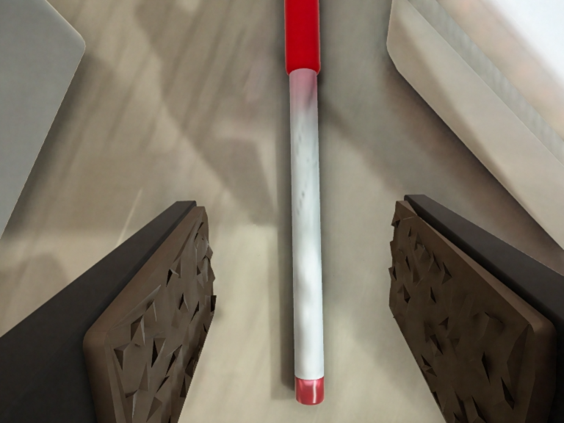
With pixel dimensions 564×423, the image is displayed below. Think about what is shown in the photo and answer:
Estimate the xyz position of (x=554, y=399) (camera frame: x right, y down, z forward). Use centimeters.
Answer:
(2.4, 1.7, 3.4)

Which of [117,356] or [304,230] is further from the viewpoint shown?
[304,230]

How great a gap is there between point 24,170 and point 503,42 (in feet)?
0.44

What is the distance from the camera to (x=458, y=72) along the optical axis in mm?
99

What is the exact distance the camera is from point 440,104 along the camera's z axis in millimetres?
122

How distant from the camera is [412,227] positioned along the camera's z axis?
0.07 m

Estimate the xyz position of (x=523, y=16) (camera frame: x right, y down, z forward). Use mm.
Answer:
(45, -37, 71)

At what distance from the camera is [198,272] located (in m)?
0.07

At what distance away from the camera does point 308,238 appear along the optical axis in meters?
0.12

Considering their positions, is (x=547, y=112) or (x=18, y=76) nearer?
(x=547, y=112)

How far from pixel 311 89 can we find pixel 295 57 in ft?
0.04

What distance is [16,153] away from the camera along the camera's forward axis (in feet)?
0.37

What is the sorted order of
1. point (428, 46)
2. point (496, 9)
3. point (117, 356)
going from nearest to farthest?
point (117, 356) < point (496, 9) < point (428, 46)

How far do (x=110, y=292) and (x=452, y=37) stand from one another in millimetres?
82

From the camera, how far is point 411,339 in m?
0.07

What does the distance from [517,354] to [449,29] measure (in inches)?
2.80

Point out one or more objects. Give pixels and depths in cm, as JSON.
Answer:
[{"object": "white pen", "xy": [304, 50], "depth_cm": 12.2}, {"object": "white plastic box", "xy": [470, 86], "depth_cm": 9.9}]

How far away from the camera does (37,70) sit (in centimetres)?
10.9
